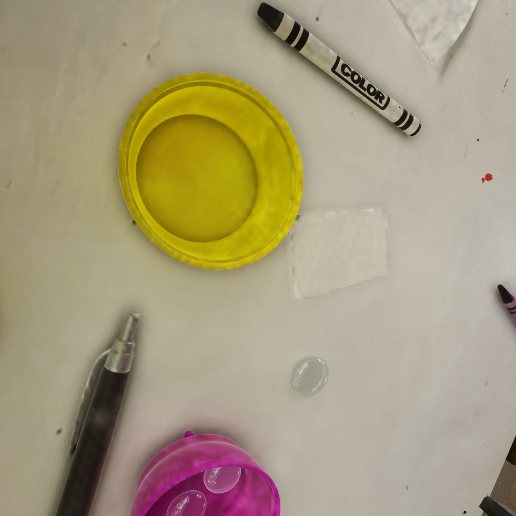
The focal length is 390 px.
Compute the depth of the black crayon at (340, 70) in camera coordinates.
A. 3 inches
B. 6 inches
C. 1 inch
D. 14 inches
B
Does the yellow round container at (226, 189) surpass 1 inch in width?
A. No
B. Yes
B
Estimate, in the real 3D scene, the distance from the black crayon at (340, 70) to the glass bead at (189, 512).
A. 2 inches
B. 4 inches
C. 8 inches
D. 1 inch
C
